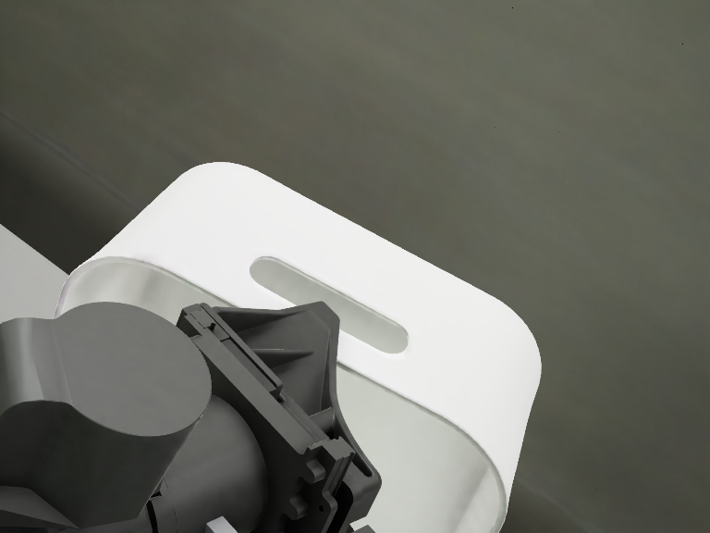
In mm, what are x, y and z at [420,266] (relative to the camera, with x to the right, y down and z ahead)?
(28, 0, 937)

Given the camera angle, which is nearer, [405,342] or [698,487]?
[405,342]

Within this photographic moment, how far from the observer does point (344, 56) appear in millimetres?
1372

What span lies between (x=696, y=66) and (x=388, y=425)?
325mm

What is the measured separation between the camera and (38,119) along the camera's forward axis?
62.58 inches

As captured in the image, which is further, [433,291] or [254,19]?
[254,19]

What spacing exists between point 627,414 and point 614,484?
6.4cm

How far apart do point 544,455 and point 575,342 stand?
0.107 metres

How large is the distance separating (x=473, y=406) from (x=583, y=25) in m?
0.423

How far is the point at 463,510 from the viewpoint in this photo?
1.028 meters

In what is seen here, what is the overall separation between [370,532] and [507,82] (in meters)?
0.602

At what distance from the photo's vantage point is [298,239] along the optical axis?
0.923 metres

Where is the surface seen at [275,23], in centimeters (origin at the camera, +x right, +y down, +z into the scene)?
(-5.2, -15.7, 139.4)

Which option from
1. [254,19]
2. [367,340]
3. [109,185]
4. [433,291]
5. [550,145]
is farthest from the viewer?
[109,185]

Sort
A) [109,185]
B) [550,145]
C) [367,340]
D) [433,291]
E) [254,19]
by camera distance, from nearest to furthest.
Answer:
[433,291] < [367,340] < [550,145] < [254,19] < [109,185]

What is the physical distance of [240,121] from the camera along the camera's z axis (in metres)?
1.460

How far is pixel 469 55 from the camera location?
131.0 centimetres

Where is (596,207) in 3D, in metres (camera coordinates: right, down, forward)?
(0.148, -0.036, 1.311)

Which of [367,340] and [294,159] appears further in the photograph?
[294,159]

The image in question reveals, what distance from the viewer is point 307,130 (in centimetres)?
142.6

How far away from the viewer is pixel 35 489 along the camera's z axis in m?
0.701

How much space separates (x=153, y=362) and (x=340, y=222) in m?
0.254

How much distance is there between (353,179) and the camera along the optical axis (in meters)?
1.424
